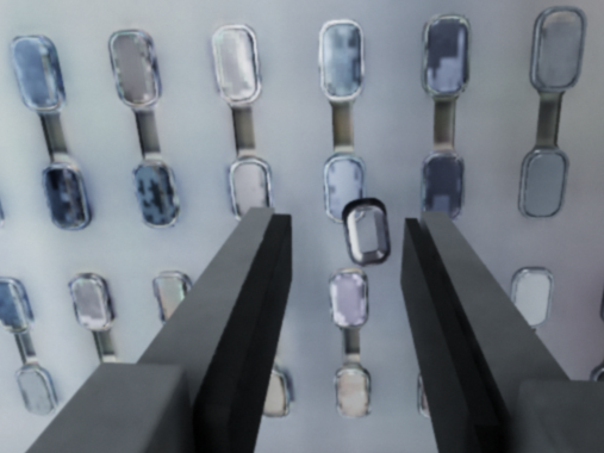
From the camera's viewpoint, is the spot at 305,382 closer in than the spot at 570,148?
nope
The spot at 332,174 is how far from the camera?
about 9.7 centimeters
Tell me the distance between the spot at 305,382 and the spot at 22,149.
about 8.4 centimeters
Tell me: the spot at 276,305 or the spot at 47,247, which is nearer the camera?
the spot at 276,305
